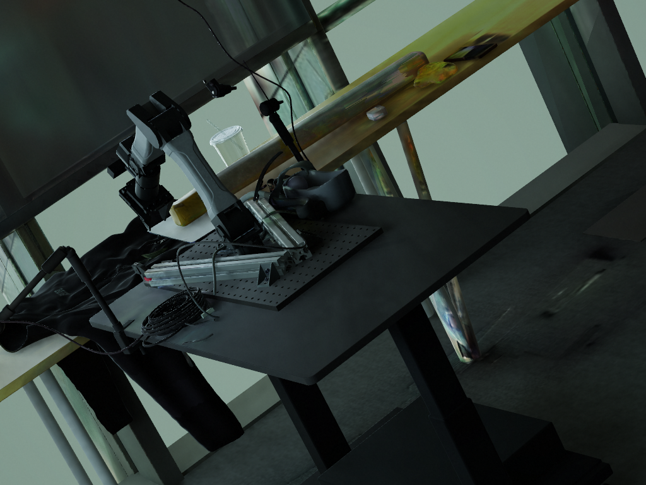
Depth-wise, the long grey roll at [366, 97] exceeds the aluminium profile bars at [243, 264] by 87 cm.
The dark phone at [482, 48] has a depth from the camera of 465 cm.
The surface at [261, 458] has a depth from the camera of 474 cm.
The camera sees the grey oval holder at [325, 191] at a depth of 391 cm.
The direct distance between the coiled black cable at [181, 298] and the surface at [261, 458] works out to 106 cm.
The estimated depth of the coiled black cable at [181, 298] from the camera is 380 cm.
